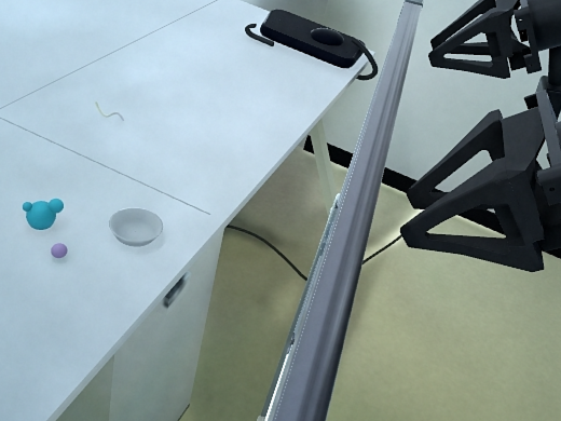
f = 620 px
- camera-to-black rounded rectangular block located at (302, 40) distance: 2007 millimeters
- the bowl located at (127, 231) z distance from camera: 1167 millimeters
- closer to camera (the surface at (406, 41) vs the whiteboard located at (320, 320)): The whiteboard located at (320, 320)
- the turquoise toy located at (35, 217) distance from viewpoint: 1102 millimeters
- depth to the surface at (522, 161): 328 millimeters
